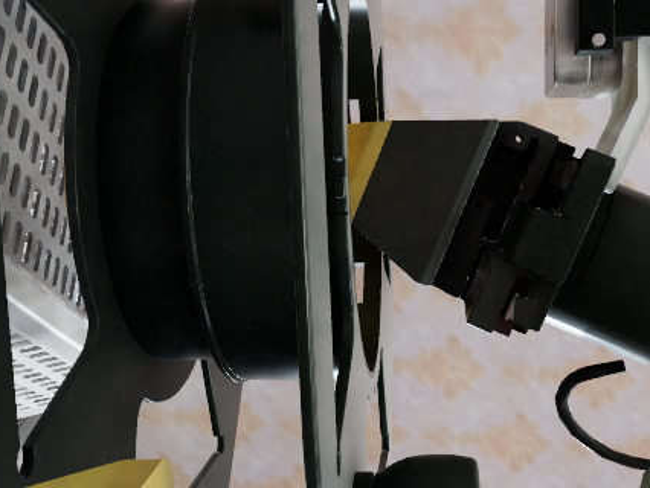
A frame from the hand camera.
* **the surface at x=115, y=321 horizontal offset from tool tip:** left by 7 centimeters
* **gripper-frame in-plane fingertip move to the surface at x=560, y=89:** right by 6 centimeters, then down by 3 centimeters
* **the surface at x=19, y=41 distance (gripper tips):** 23 centimeters
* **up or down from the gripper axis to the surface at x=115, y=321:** down
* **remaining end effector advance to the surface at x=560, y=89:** 23 centimeters
